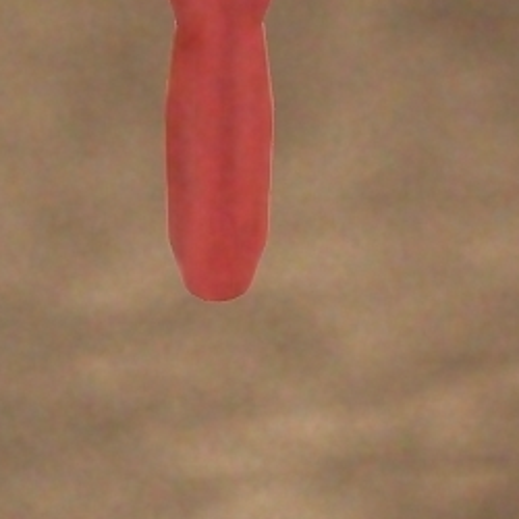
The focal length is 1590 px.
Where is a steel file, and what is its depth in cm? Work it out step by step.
Location: (223, 212)
Opposite edges: (164, 103), (273, 103)
Apparent size = 273 − 164 = 109 px
Actual size ≈ 1.5 cm
Distance from the camera = focal length × actual size ÷ apparent size = 1590 × 1.5 ÷ 109 = 21.9 cm
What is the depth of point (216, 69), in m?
0.215
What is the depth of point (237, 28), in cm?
21.0
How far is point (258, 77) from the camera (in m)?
0.219
